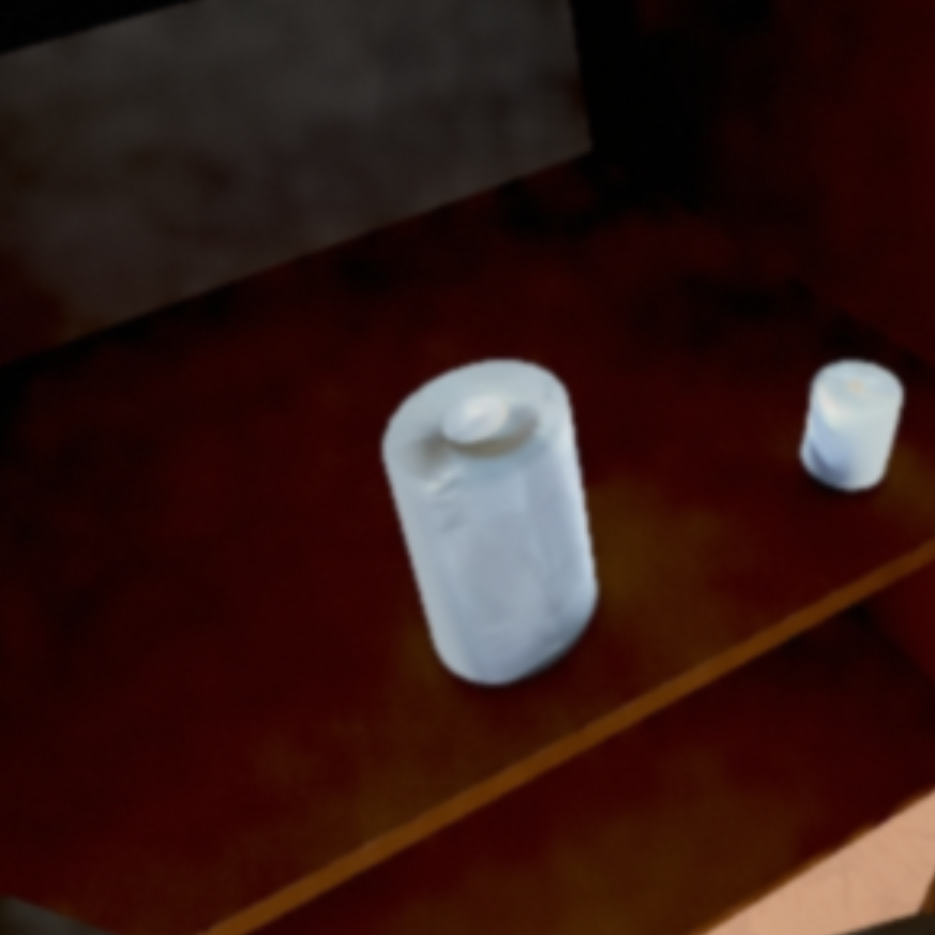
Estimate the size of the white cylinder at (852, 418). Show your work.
Actual size ≈ 9.2 cm
Opposite edges: (842, 487), (861, 363)
Size in the image = √((861 − 842)² + (487 − 363)²) = 125 px
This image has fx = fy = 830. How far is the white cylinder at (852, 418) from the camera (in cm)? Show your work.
Distance from the camera = focal length × actual size ÷ size in the image = 830 × 9.2 ÷ 125 = 61.1 cm
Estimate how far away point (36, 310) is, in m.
0.993
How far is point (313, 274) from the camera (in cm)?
102.5
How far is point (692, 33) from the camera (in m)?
0.823
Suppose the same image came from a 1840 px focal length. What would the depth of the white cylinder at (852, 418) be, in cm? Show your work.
Distance from the camera = focal length × actual size ÷ size in the image = 1840 × 9.2 ÷ 125 = 135.4 cm
